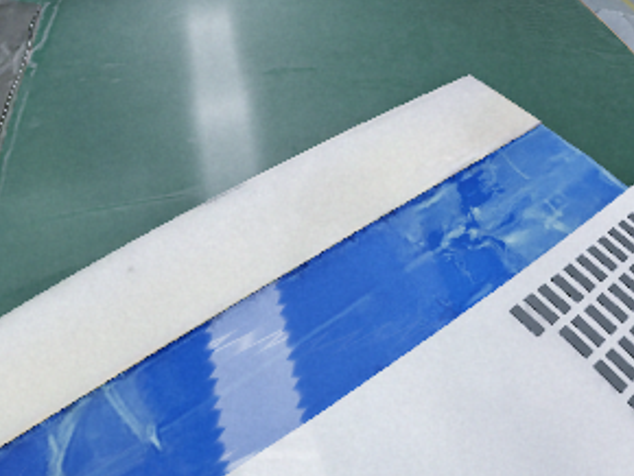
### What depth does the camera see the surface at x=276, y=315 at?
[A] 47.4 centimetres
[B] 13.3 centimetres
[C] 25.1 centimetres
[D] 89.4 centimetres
[B] 13.3 centimetres

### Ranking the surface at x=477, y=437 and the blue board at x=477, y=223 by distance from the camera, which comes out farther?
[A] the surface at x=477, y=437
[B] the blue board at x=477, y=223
[B] the blue board at x=477, y=223

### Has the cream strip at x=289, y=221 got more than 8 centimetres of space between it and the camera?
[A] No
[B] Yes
[B] Yes

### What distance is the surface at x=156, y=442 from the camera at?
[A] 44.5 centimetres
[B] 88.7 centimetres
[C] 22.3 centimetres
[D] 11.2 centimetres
[D] 11.2 centimetres

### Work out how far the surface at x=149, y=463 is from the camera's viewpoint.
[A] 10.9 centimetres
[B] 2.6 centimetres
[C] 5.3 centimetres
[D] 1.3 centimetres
[A] 10.9 centimetres

